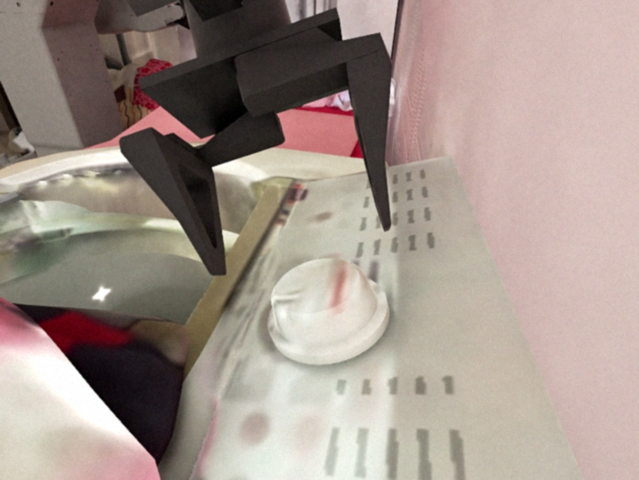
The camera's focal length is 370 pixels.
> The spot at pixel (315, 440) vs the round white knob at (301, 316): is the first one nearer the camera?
Yep
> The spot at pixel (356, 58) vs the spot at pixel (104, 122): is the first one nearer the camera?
Yep
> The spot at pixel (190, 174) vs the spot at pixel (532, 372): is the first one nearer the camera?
Nope
